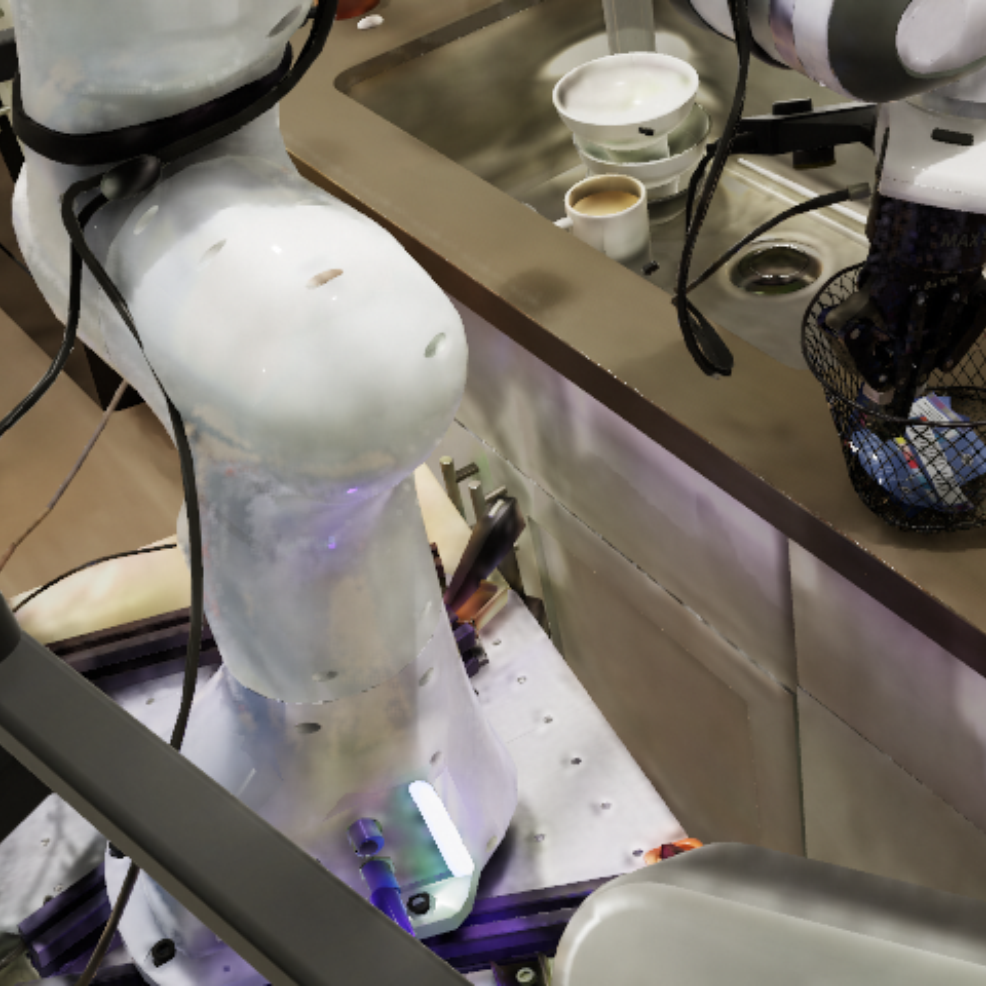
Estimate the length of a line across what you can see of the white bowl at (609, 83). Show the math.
Actual span ≈ 14.6 cm
Opposite edges: (556, 108), (691, 108)
Apparent span = 691 − 556 = 135 px
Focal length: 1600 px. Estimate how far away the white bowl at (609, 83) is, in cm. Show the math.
Distance = focal length × actual span / apparent span = 1600 × 14.6 / 135 = 173.0 cm
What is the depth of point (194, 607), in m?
0.598
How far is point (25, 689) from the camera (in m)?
0.389
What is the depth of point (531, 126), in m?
1.802
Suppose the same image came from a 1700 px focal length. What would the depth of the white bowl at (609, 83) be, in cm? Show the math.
Distance = focal length × actual span / apparent span = 1700 × 14.6 / 135 = 183.9 cm
